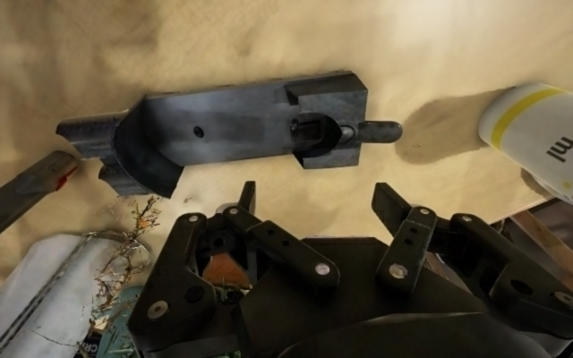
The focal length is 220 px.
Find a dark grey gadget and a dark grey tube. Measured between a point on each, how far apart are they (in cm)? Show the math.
Dark grey gadget: at (175, 127), depth ≈ 27.1 cm
Dark grey tube: at (56, 162), depth ≈ 28.4 cm
Difference across the image ≈ 16.2 cm
Depth difference = 28.4 − 27.1 = 1.3 cm
Total distance = √(difference across the image² + depth difference²) = √(16.2² + 1.3²) = 16.3 cm
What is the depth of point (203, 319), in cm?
6.8
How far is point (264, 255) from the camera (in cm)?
9.9
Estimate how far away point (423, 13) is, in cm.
22.0
